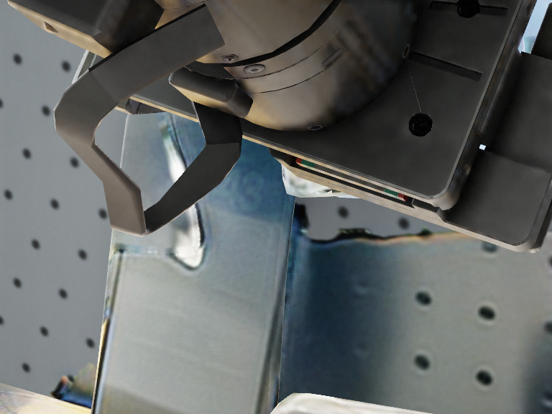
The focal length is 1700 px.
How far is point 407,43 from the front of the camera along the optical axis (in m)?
0.408

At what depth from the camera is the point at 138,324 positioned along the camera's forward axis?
2.078ft

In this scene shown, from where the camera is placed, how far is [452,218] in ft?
1.375

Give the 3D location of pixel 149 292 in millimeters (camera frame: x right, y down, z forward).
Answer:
(-47, 32, 631)

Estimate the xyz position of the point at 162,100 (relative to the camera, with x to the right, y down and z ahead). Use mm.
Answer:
(-29, -27, 428)

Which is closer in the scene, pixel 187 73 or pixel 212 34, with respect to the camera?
pixel 212 34

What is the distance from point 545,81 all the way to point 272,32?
9.9cm

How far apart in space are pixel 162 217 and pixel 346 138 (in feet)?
0.189

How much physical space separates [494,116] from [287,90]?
2.34 inches

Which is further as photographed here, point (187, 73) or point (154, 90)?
point (154, 90)

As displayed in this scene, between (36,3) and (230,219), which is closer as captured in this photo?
(36,3)

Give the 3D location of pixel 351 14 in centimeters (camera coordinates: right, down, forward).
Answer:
(1.6, -4.2, 36.9)

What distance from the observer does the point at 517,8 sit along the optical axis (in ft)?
1.331

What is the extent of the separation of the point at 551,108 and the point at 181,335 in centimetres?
23.8

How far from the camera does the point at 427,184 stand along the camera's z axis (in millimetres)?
403

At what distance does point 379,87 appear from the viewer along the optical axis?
407 mm

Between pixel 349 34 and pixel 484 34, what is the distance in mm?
46

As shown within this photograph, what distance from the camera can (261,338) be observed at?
1.998 ft

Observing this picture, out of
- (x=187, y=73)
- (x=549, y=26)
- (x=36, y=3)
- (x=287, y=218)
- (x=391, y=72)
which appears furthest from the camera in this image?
(x=287, y=218)

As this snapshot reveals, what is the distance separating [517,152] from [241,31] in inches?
4.06

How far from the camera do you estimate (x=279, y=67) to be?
0.370 meters

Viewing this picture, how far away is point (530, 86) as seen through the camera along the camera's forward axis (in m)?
0.424

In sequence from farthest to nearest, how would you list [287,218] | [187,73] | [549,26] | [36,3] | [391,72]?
[287,218] > [549,26] > [391,72] > [187,73] > [36,3]
